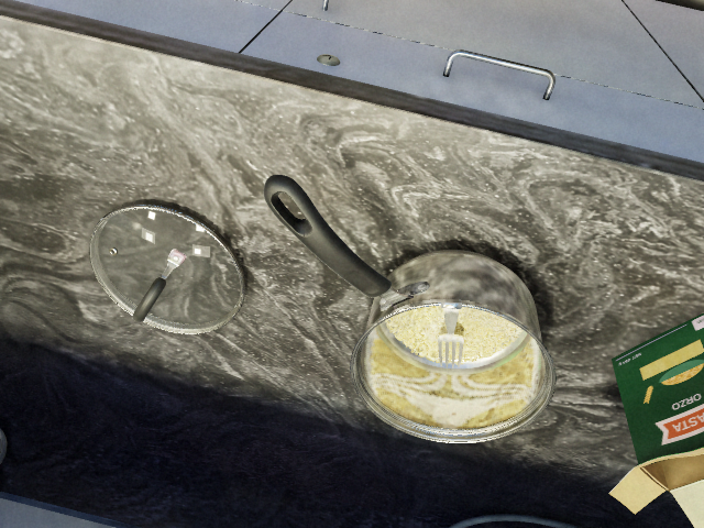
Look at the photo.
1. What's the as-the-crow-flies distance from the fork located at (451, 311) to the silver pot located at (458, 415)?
0.143 m.
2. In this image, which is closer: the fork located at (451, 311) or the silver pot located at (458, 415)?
The fork.
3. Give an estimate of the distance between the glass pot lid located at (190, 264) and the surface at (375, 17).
0.364 m.
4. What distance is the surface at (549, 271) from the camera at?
0.546 m.
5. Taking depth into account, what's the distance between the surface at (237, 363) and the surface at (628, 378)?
0.424 m.
